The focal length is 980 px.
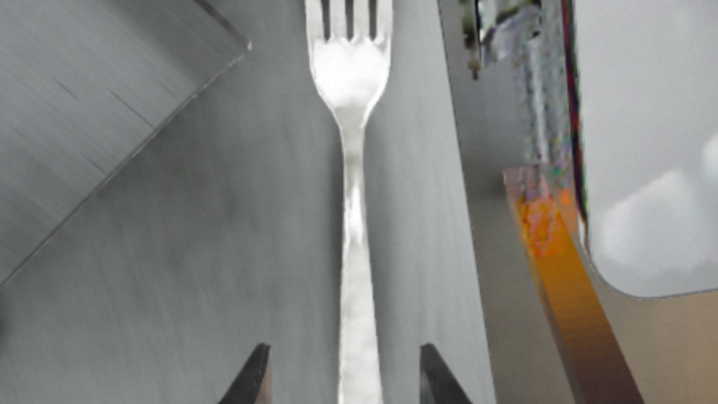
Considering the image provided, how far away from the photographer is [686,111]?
0.922 ft

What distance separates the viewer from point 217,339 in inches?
12.80

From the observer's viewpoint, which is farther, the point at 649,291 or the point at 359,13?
the point at 649,291

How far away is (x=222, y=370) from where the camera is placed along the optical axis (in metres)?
0.330

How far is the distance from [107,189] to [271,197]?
0.050 meters

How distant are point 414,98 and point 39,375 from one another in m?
0.158

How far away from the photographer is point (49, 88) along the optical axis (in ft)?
0.734

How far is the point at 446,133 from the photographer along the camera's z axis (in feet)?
0.968

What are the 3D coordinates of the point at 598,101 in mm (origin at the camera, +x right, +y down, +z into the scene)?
(68, -28, 279)

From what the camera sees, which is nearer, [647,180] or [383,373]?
[647,180]

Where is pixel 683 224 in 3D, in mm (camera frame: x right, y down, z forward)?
(97, 7, 296)

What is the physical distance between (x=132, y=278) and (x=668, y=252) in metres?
0.168

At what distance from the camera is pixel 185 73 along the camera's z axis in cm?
21.4

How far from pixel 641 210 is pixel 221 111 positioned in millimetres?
128

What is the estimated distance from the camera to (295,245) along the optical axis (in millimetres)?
311

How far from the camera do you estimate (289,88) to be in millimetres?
289

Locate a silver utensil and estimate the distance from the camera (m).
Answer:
(342,80), 0.285 m

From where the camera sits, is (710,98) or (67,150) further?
(710,98)
